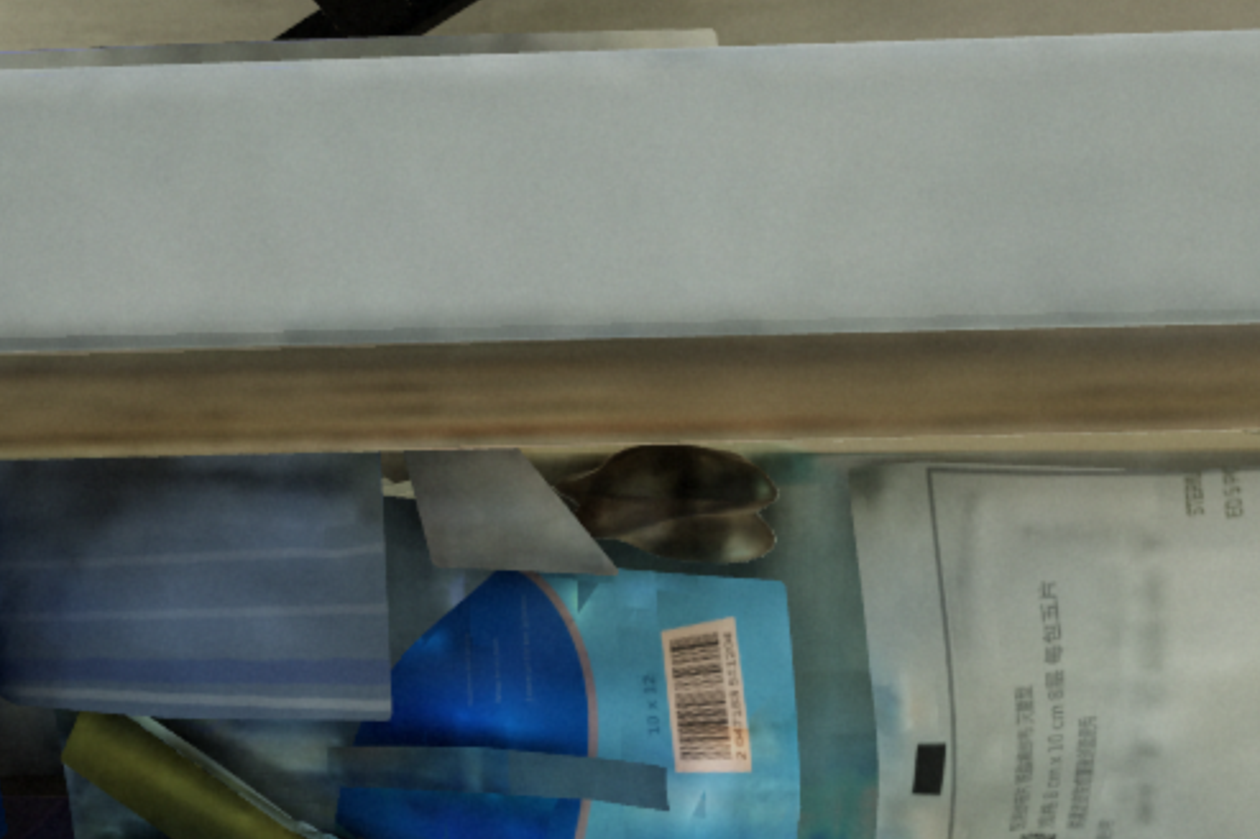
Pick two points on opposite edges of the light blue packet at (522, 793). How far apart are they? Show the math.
Physical size ~ 10.0 cm
Endpoints: (327, 766), (797, 833)
Size in pixels = sqrt((797 - 327)**2 + (833 - 766)**2) = 475 px
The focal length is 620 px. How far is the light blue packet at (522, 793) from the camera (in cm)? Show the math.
Distance from the camera = focal length * physical size / size in pixels = 620 * 10.0 / 475 = 13.1 cm
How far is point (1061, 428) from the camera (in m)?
0.08
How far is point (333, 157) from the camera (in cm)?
4.5
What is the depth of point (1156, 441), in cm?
14.9
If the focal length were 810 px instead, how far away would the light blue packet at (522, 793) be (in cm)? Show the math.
Distance from the camera = focal length * physical size / size in pixels = 810 * 10.0 / 475 = 17.1 cm
